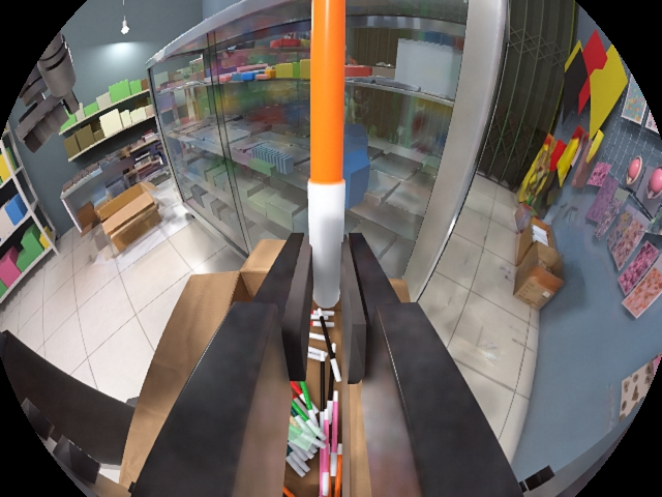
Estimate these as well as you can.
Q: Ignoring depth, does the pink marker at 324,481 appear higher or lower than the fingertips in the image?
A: lower
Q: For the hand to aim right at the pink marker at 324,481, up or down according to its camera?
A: down
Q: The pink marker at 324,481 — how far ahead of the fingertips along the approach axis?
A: roughly 0.4 in
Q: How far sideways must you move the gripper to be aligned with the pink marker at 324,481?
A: left by 0.3 in
